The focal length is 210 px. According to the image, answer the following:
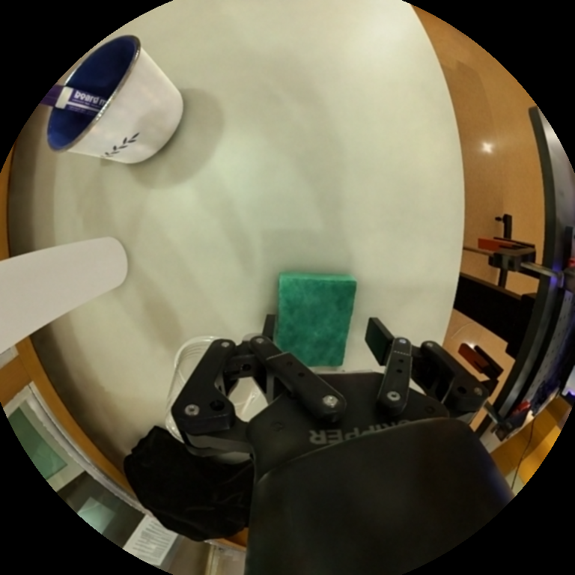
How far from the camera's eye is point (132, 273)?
0.172m

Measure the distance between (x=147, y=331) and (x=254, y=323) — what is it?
0.120 meters

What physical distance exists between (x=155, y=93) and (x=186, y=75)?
8.0 cm

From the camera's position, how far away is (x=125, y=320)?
18.7cm

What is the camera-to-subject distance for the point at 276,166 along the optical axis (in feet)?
0.487

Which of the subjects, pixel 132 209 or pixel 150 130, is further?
pixel 132 209

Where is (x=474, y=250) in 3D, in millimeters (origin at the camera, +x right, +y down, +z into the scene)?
(258, -51, 211)

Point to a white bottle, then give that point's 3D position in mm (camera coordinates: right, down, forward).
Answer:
(78, 268), at (-155, -14, 104)

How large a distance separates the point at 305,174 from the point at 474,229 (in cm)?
133.9

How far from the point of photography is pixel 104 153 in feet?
0.305

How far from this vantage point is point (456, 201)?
152 mm

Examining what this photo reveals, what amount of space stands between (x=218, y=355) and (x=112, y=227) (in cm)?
18.1

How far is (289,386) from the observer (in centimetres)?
7.9

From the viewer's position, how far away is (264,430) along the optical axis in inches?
2.38

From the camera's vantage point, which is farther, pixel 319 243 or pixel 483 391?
pixel 319 243

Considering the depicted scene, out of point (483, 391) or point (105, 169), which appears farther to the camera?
point (105, 169)

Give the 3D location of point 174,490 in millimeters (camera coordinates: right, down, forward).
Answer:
(-179, 320, 192)

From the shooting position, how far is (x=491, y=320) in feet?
0.810

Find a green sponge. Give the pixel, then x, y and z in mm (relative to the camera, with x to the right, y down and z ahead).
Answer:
(314, 296), at (20, 7, 158)
